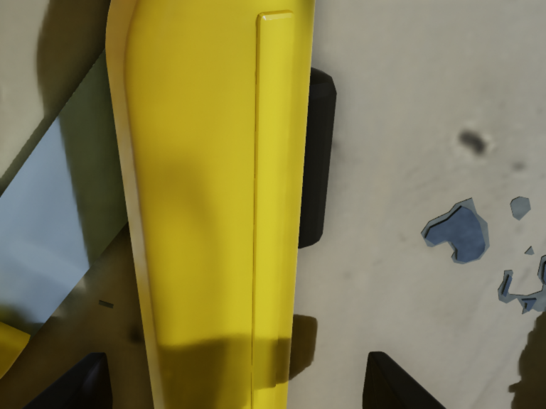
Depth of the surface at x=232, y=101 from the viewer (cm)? The surface at x=232, y=101 sits about 7.1 cm away.
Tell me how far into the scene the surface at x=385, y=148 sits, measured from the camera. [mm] It's about 101 mm away.
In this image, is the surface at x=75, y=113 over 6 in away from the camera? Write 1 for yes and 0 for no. 0
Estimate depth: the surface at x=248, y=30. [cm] About 6.7 cm from the camera.
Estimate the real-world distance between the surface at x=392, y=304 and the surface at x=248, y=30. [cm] About 7.4 cm, straight-line.
